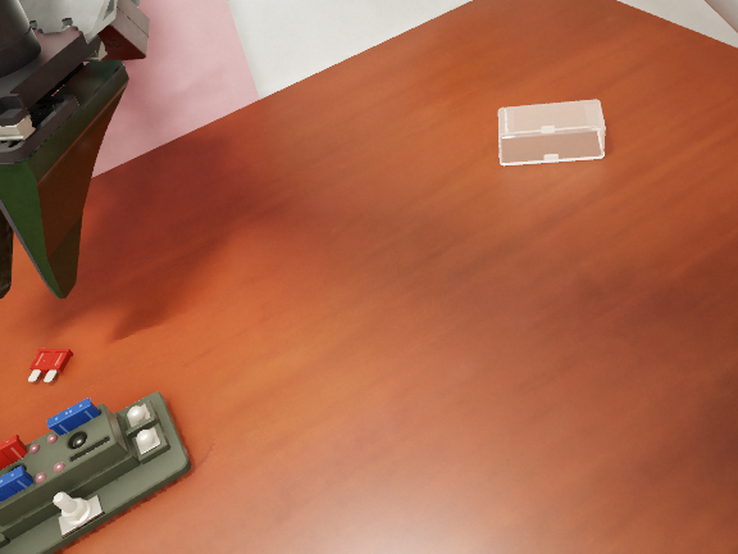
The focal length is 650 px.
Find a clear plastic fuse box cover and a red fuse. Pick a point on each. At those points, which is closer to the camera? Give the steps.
Clear plastic fuse box cover: at (541, 139), depth ≈ 38.6 cm
Red fuse: at (46, 358), depth ≈ 35.0 cm
Depths: 35.0 < 38.6
Closer to the camera: red fuse
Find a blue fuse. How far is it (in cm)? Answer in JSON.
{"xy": [62, 426], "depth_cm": 28.5}
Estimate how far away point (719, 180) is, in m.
0.36
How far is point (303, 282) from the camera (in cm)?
36.3
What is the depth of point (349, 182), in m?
0.42
